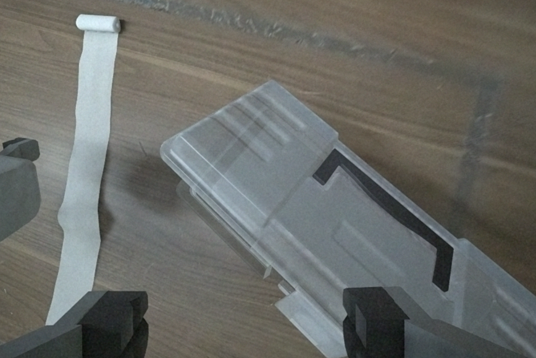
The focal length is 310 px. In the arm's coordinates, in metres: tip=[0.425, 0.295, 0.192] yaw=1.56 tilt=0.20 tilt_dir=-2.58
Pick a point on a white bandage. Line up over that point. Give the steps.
White bandage: pixel (86, 189)
Spot straight below the gripper: (268, 240)
Gap right in the image ≈ -0.240 m
Gap up in the image ≈ 0.031 m
Image right, in the arm's axes = (cos(yaw), sin(yaw)) = (cos(1.56), sin(1.56)) = (0.011, 1.000)
Image up, in the arm's axes = (-sin(yaw), cos(yaw)) = (-1.000, 0.011)
Move = gap right × image right + gap up × image up = -0.240 × (0.011, 1.000) + 0.031 × (-1.000, 0.011) = (-0.034, -0.240) m
Goal = tip + move = (0.425, 0.295) + (-0.034, -0.240) = (0.391, 0.055) m
Distance to move = √((-0.034)² + (-0.240)²) = 0.242 m
Lined up to begin with (within 0.02 m)? 0.242 ≥ 0.02, so no
